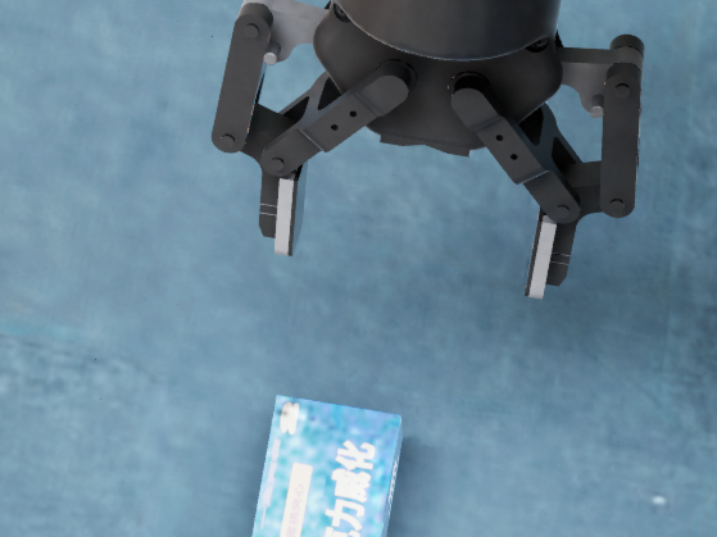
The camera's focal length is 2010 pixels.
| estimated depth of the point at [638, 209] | 914 mm |
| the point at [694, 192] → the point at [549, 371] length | 106 mm |
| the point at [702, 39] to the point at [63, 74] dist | 297 mm |
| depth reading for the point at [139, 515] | 884 mm |
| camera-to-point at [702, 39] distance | 933 mm |
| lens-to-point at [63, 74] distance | 934 mm |
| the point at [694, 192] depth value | 915 mm |
